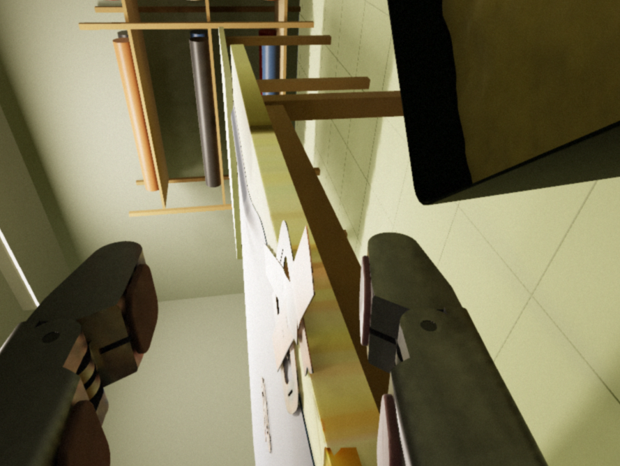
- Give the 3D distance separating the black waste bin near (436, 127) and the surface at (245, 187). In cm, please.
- Around 35 cm
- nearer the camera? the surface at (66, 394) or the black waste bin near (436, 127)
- The surface at (66, 394)
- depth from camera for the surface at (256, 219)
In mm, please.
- Around 520 mm
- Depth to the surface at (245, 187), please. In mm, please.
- Around 719 mm
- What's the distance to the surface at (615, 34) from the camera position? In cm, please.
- Around 45 cm
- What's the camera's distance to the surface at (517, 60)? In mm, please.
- Around 589 mm
